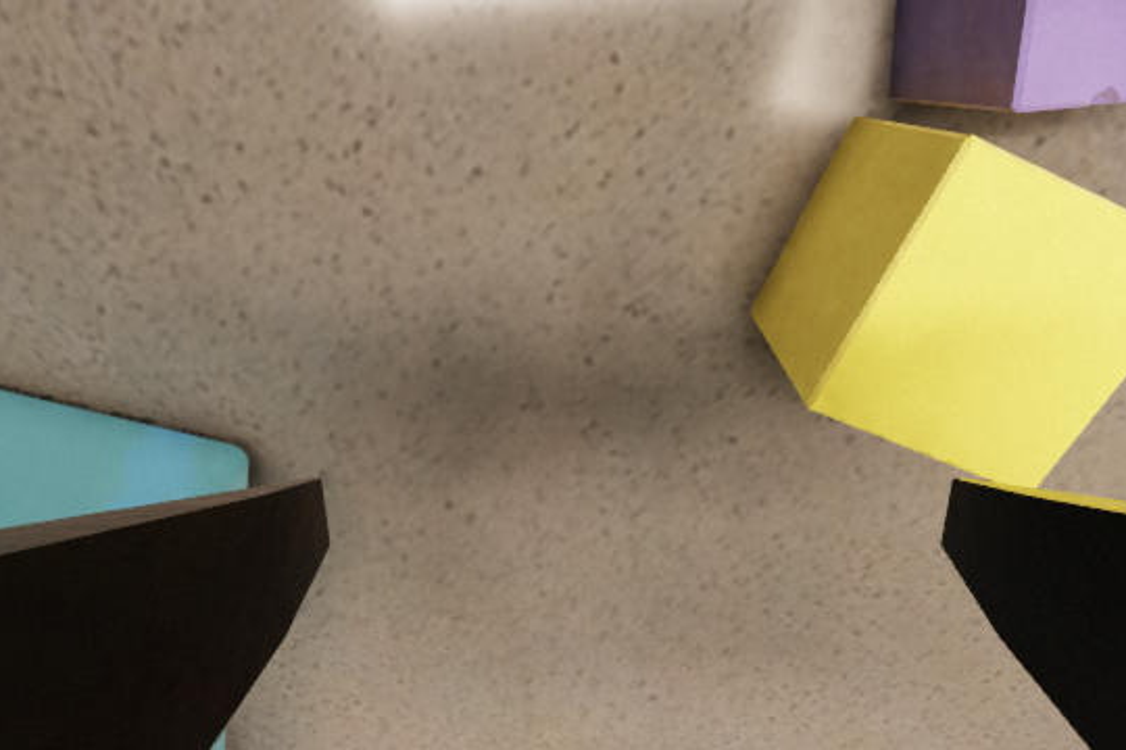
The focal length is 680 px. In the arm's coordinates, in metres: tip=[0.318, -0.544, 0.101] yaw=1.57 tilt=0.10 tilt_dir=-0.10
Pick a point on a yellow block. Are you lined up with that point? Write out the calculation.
Yellow block: pixel (1029, 267)
Where the gripper would land: (619, 278)
Gap right in the picture: about 0.073 m
Gap up in the picture: about 0.019 m
Picture right, in the arm's axes = (cos(yaw), sin(yaw)) = (cos(1.57), sin(1.57)) = (0.001, 1.000)
Picture up, in the arm's axes = (-sin(yaw), cos(yaw)) = (-1.000, 0.001)
Move = gap right * picture right + gap up * picture up = 0.073 * (0.001, 1.000) + 0.019 * (-1.000, 0.001) = (-0.019, 0.073) m
Target = tip + move = (0.318, -0.544) + (-0.019, 0.073) = (0.299, -0.471) m
Length of the move = sqrt((-0.019)^2 + 0.073^2) = 0.075 m
Lined up (within 0.02 m)? 0.075 >= 0.02, so no
